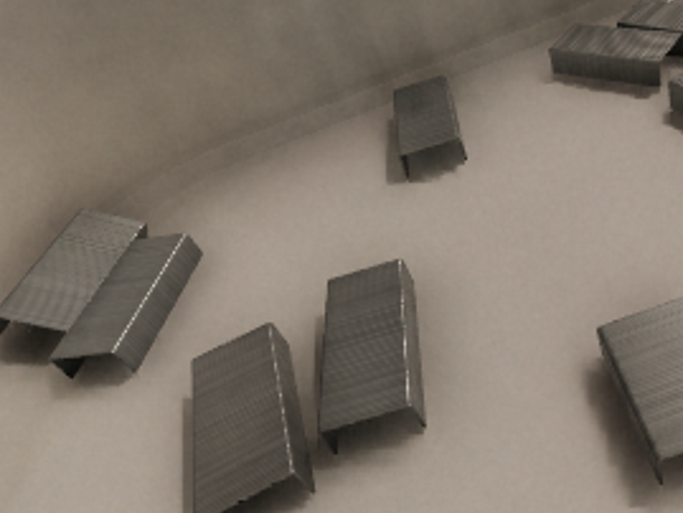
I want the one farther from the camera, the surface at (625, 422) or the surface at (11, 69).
the surface at (11, 69)
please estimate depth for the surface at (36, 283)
127 mm
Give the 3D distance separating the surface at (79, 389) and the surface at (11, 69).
64 mm
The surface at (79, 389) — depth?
118 mm
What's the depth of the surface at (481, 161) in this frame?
117 mm
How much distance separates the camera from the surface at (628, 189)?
96 mm
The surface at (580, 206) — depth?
98 mm
